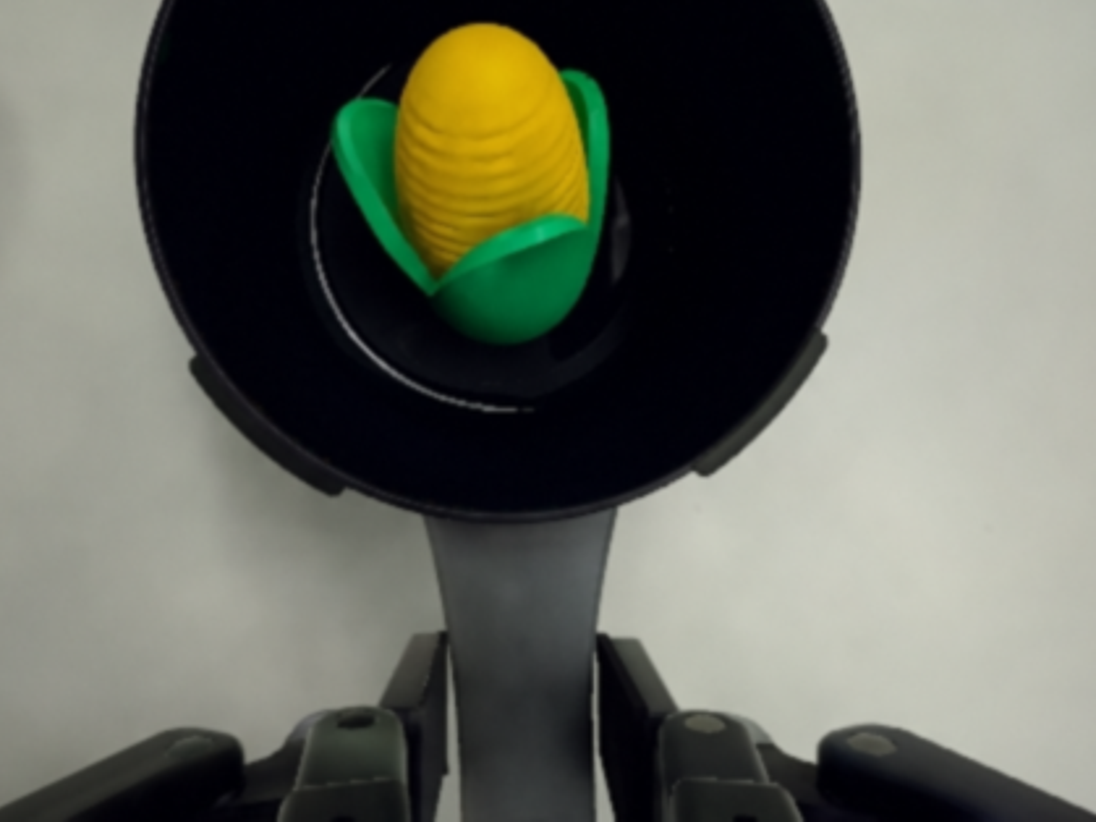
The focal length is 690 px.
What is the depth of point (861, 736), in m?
0.083
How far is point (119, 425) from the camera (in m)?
0.189
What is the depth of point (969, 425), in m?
0.190
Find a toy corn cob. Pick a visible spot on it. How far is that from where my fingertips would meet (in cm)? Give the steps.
Where the fingertips would meet: at (522, 694), depth ≈ 13.1 cm
Toy corn cob: at (482, 95), depth ≈ 11.1 cm
Forward = object depth - fingertip depth = 11.1 - 13.1 = -2.0 cm
Right of the fingertips ≈ -0.7 cm
Down from the fingertips ≈ -10.6 cm
Straight-line distance = √(forward² + right² + down²) = √((-2.0)² + (-0.7)² + (-10.6)²) = 10.8 cm
